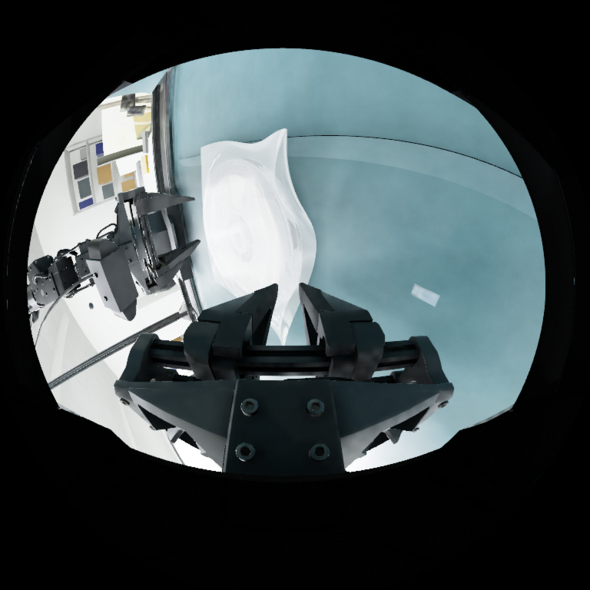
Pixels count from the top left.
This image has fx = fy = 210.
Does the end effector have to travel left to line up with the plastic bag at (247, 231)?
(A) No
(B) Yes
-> B
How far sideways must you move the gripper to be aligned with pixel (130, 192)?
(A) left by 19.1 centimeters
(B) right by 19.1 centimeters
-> A
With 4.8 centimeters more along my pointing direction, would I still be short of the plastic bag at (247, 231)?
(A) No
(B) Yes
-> B
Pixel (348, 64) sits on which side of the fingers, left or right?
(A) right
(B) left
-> A
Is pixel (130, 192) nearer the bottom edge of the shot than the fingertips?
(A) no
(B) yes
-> A
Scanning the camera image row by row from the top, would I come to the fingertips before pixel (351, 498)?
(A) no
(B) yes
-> B
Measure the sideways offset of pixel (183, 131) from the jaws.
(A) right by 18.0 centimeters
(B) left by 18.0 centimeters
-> B
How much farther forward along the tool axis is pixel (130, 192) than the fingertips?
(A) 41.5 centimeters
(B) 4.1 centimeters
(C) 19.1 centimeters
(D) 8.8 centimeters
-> D
